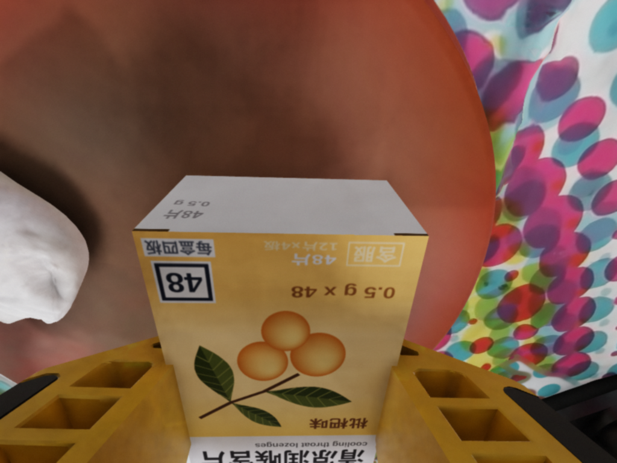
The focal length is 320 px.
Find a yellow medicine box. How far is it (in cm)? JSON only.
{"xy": [228, 273], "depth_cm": 5.8}
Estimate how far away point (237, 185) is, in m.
0.074
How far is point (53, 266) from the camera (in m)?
0.120
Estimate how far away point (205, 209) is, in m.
0.062
